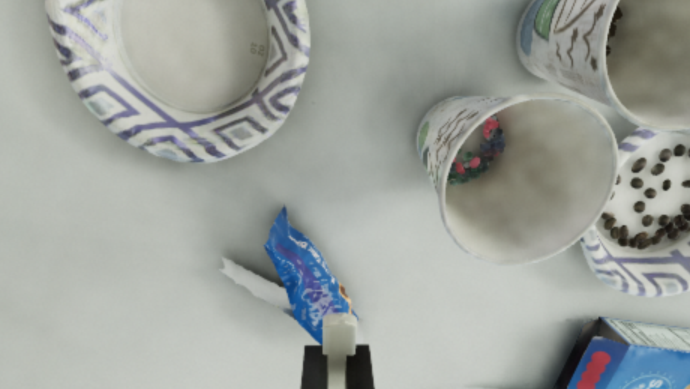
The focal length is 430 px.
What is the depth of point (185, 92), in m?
0.293
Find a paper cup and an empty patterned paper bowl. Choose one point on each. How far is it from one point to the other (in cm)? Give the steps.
Paper cup: pixel (503, 206), depth ≈ 27.3 cm
Empty patterned paper bowl: pixel (219, 47), depth ≈ 28.2 cm
Difference across the image ≈ 21.2 cm
Depth difference = 28.2 - 27.3 = 0.9 cm
Distance = √(difference across the image² + depth difference²) = √(21.2² + 0.9²) = 21.2 cm
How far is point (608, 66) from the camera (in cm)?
27.6
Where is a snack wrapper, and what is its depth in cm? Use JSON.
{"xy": [302, 278], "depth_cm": 30.8}
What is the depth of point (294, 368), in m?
0.393
